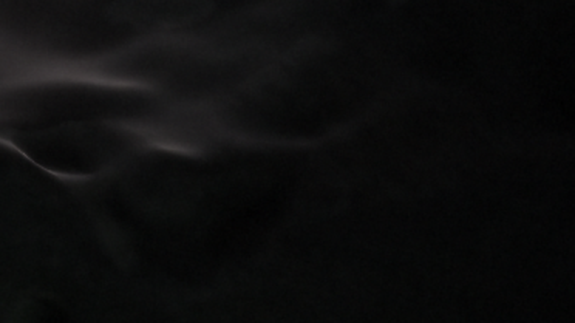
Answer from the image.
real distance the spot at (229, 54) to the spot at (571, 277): 3 centimeters
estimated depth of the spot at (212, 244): 8 centimeters
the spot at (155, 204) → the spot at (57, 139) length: 1 centimeter
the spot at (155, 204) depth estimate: 8 centimeters
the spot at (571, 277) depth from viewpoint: 8 centimeters
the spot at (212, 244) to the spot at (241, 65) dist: 2 centimeters
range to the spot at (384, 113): 9 centimeters
